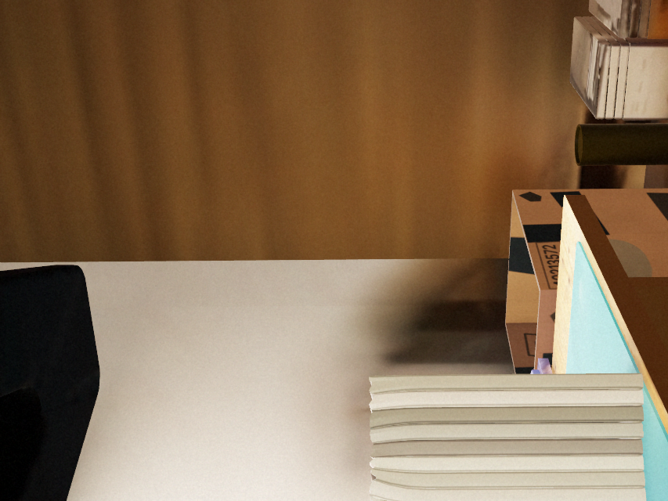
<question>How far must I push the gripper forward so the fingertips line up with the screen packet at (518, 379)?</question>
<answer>37.0 centimetres</answer>
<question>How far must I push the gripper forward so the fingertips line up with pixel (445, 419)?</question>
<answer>35.9 centimetres</answer>
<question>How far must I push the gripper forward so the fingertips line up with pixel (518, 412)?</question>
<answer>36.1 centimetres</answer>
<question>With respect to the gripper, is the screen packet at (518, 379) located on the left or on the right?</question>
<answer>Right</answer>
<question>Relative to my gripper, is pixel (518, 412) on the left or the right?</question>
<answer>Right</answer>
